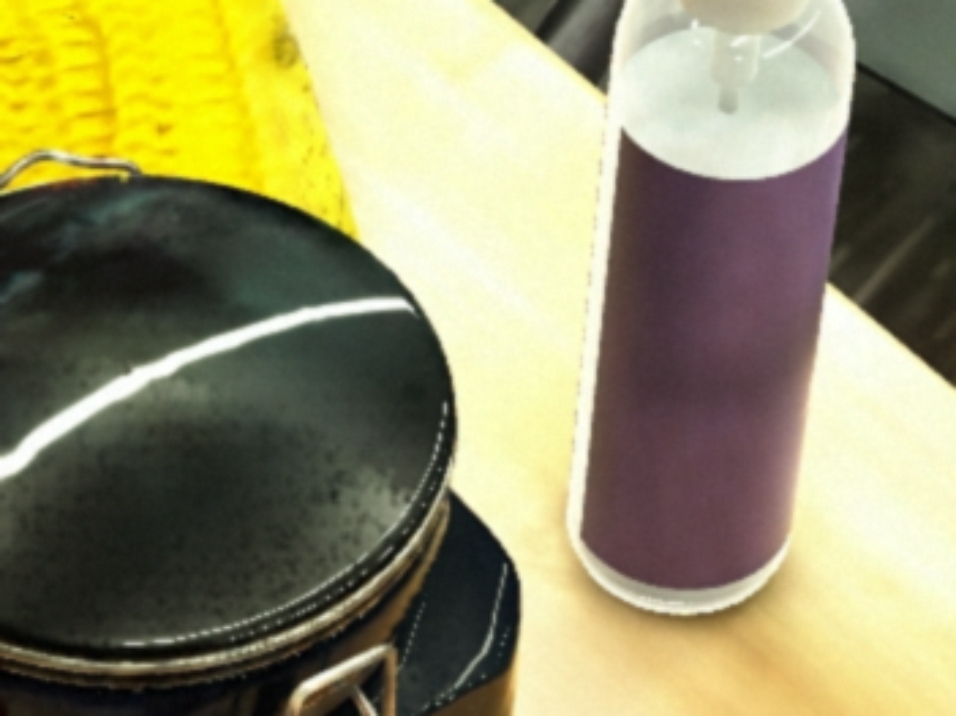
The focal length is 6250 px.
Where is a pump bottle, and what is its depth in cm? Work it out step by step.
Location: (687, 515)
Endpoints: (589, 269), (824, 301)
Apparent size = sqrt((824 - 589)^2 + (301 - 269)^2) = 237 px
True size: about 4.6 cm
Depth = focal length * true size / apparent size = 6250 * 4.6 / 237 = 121.3 cm
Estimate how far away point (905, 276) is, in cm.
267.2
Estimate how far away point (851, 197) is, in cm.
270.0
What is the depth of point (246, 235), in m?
1.083
